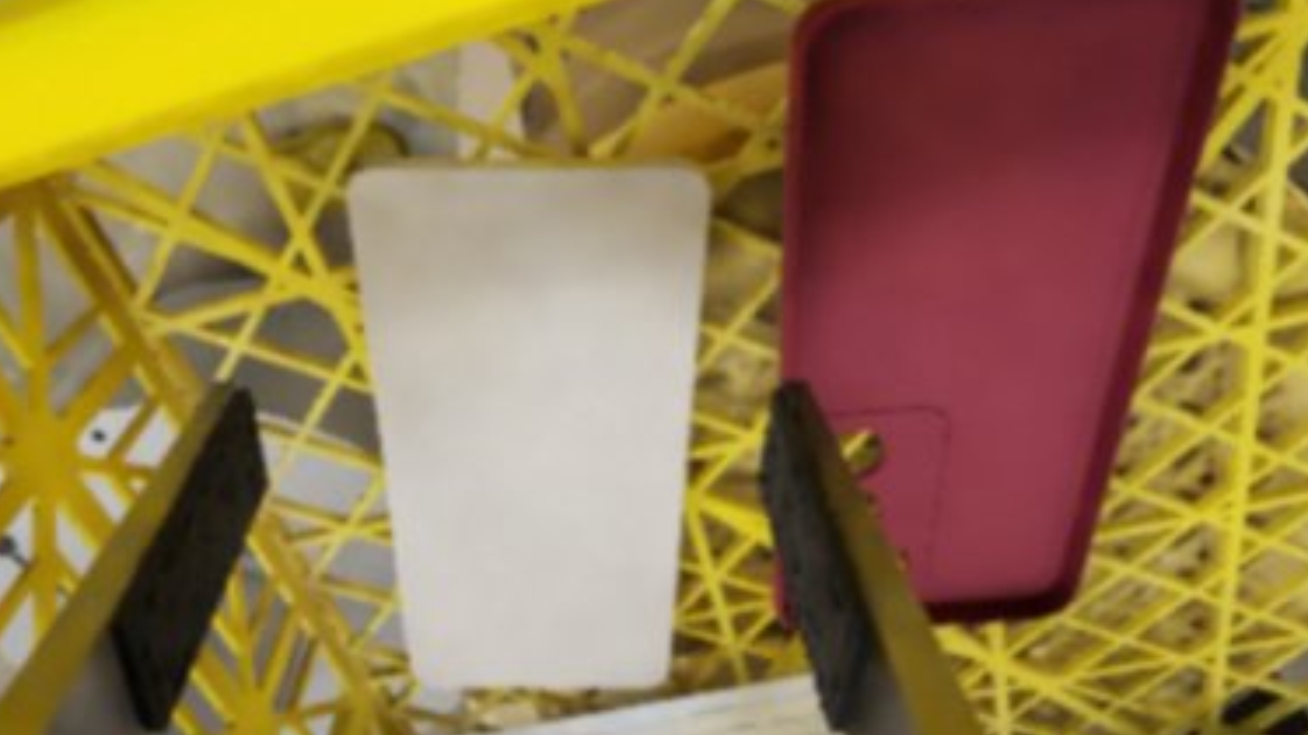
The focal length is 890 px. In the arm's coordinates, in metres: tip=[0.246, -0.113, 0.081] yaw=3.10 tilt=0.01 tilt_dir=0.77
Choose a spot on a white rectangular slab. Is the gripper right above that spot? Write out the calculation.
White rectangular slab: at (543, 467)
Going straight down, the gripper lands at: (521, 321)
Offset right in the image ≈ 0.005 m
Offset up in the image ≈ -0.041 m
Image right, in the arm's axes = (cos(yaw), sin(yaw)) = (cos(3.10), sin(3.10)) = (-0.999, 0.042)
Image up, in the arm's axes = (-sin(yaw), cos(yaw)) = (-0.042, -0.999)
Move = offset right · image right + offset up · image up = 0.005 · (-0.999, 0.042) + (-0.041) · (-0.042, -0.999) = (-0.003, 0.041) m
Target = tip + move = (0.246, -0.113) + (-0.003, 0.041) = (0.243, -0.072) m
Length of the move = √((-0.003)² + 0.041²) = 0.041 m
Lined up (within 0.02 m)? 0.041 ≥ 0.02, so no
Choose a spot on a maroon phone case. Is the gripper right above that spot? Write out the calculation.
Maroon phone case: at (911, 180)
Going straight down, the gripper lands at: (521, 321)
Offset right in the image ≈ 0.080 m
Offset up in the image ≈ 0.031 m
Image right, in the arm's axes = (cos(yaw), sin(yaw)) = (cos(3.10), sin(3.10)) = (-0.999, 0.042)
Image up, in the arm's axes = (-sin(yaw), cos(yaw)) = (-0.042, -0.999)
Move = offset right · image right + offset up · image up = 0.080 · (-0.999, 0.042) + 0.031 · (-0.042, -0.999) = (-0.081, -0.028) m
Target = tip + move = (0.246, -0.113) + (-0.081, -0.028) = (0.165, -0.141) m
Length of the move = √((-0.081)² + (-0.028)²) = 0.086 m
Lined up (within 0.02 m)? 0.086 ≥ 0.02, so no
